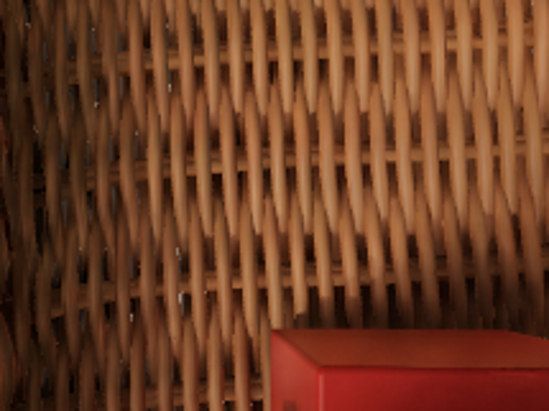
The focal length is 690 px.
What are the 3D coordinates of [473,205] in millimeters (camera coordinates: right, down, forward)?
(41, 0, 157)

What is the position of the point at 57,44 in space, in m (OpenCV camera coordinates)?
(-0.047, -0.035, 0.142)

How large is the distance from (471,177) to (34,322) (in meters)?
0.10

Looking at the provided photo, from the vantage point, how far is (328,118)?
0.15 meters

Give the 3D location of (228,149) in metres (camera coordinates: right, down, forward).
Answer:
(-0.011, -0.012, 0.147)

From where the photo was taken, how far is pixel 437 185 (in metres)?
0.15

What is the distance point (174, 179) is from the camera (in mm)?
145

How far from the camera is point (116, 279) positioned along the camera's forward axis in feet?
0.46

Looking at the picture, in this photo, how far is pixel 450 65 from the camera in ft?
0.53

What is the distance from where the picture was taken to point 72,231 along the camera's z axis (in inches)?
5.57

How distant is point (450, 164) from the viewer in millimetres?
156

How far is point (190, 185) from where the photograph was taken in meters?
0.15

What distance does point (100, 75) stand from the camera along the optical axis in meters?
0.14
